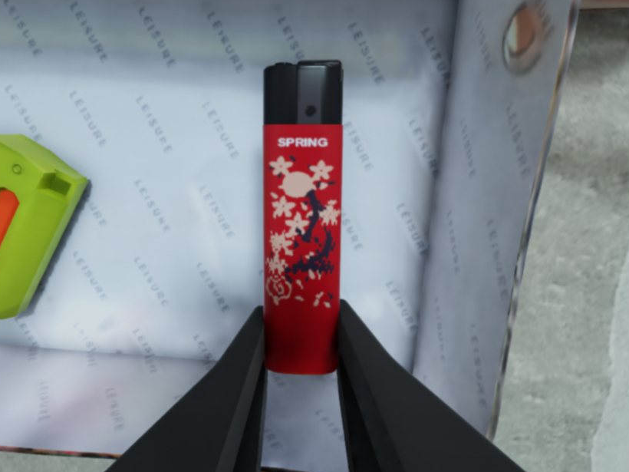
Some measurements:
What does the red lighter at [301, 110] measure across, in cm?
2.0

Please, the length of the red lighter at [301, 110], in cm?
8.1

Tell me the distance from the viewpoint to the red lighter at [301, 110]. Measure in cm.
8.8

